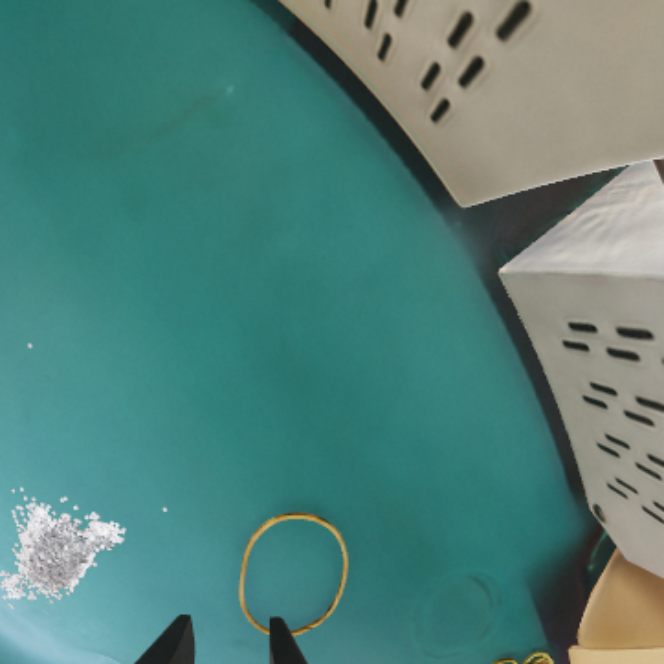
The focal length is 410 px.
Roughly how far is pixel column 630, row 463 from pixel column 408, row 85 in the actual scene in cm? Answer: 9.3
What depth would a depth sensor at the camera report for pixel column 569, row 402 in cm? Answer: 9.5
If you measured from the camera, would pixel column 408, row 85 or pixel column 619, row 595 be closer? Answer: pixel column 408, row 85
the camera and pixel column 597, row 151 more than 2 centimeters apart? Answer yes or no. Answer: yes
